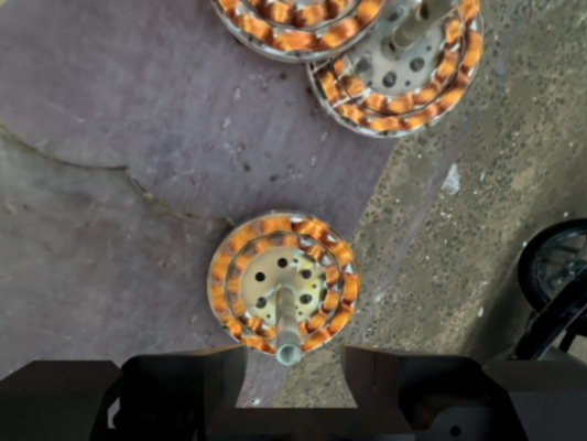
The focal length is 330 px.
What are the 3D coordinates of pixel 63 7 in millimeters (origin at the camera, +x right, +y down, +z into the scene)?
(-140, -130, 194)

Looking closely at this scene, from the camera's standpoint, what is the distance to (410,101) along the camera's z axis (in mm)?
234

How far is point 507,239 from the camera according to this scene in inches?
70.22

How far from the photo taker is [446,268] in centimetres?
169.5

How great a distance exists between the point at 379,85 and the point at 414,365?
0.623 ft

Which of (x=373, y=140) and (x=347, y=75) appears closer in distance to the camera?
(x=347, y=75)

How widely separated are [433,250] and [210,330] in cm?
153.3

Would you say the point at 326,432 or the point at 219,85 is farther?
the point at 219,85

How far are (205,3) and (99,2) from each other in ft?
0.21

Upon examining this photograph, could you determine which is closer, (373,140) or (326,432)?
(326,432)

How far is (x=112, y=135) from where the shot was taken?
0.730ft

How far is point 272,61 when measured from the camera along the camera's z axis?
24.4cm

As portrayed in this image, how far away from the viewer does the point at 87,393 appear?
0.282 ft

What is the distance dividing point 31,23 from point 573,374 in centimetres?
30.6

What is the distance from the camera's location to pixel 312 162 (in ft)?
0.92

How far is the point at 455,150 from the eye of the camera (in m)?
1.48

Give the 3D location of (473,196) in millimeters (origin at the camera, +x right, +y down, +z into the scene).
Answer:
(863, -115, 1602)
